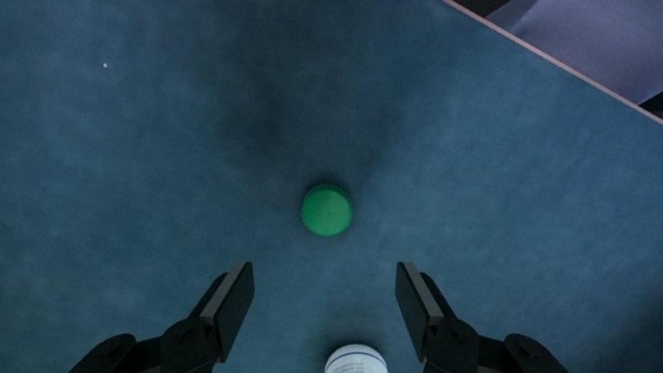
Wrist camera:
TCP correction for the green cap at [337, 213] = 0.8 cm to the right, 0.6 cm up.
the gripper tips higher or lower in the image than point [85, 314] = Higher.
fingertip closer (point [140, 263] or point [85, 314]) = Point [140, 263].
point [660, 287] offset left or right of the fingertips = 32.6 cm to the right.
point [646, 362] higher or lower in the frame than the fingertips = Lower.
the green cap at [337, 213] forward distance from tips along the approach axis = 7.0 cm.
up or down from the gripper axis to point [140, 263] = Down.
